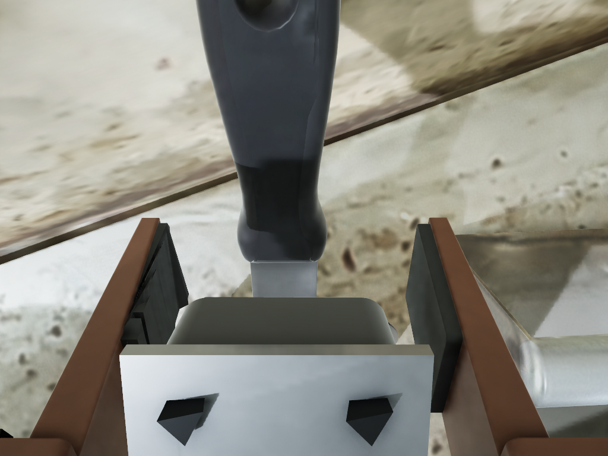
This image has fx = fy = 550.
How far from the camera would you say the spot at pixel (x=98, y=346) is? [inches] 4.0 inches
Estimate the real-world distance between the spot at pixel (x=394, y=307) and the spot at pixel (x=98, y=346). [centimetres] 24.3 centimetres
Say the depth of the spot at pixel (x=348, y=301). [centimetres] 6.3 centimetres
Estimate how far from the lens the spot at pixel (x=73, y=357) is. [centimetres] 9.9 centimetres
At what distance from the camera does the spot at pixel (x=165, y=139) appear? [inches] 9.8 inches
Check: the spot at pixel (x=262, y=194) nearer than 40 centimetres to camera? Yep
